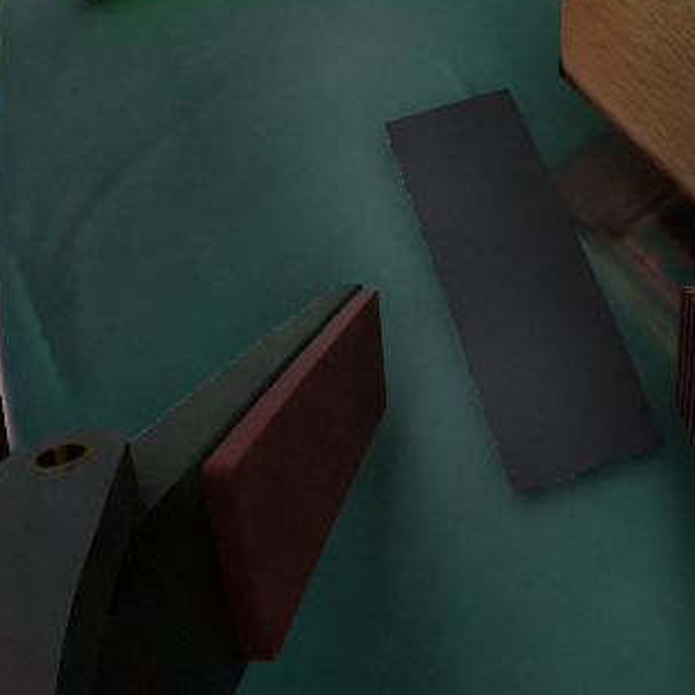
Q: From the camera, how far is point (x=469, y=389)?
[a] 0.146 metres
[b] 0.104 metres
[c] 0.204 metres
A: [a]
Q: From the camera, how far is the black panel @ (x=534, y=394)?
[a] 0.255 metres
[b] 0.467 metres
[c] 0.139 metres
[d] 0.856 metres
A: [c]
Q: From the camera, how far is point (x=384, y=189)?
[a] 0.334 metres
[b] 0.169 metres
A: [b]
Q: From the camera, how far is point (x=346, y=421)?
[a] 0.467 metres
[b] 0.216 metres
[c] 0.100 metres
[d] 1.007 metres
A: [c]
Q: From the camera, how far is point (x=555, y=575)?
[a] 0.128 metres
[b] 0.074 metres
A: [a]
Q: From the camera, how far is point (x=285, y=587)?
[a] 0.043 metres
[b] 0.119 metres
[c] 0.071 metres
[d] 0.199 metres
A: [c]
